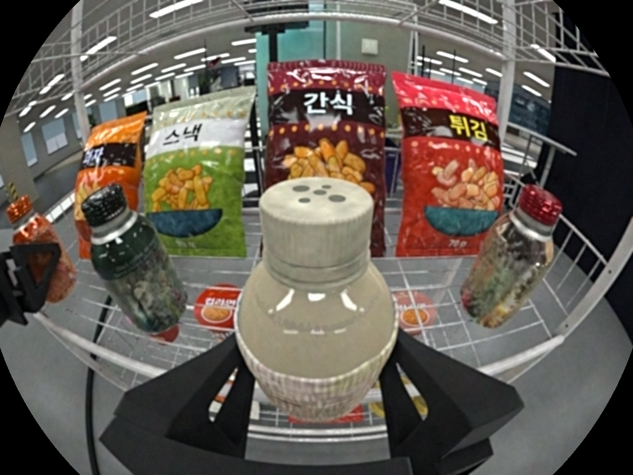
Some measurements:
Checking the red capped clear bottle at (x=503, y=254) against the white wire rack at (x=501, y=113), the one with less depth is the red capped clear bottle.
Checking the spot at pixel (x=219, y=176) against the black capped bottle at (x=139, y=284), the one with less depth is the black capped bottle at (x=139, y=284).
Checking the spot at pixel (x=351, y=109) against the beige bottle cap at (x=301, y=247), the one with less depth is the beige bottle cap at (x=301, y=247).
